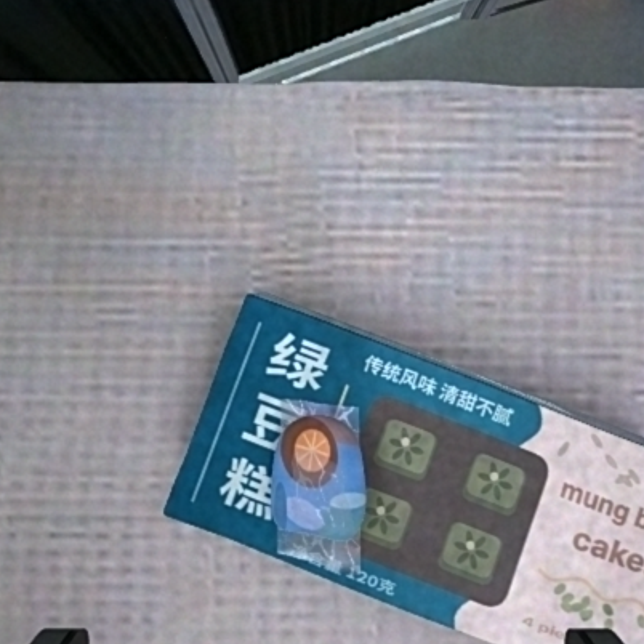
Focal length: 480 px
Prompt: Please compute the straight-line distance between the small blue packet at (316,503) and pixel (502,612).
Response: 0.088 meters

Prompt: How long would a straight line from pixel (494,595) to pixel (225,460) be?
Response: 0.118 meters

Prompt: The small blue packet at (316,503) is how far from the camera?
Response: 0.187 meters

Prompt: Tell me if pixel (502,612) is nearer to the camera than 0.13 meters.
Response: no

Prompt: Give the depth of pixel (225,460) relative to the camera.
Response: 0.200 meters

Prompt: How far does pixel (494,595) lie from the point of view of this shot?
Response: 0.204 meters

Prompt: Say the depth of pixel (523,510).
Response: 0.201 meters

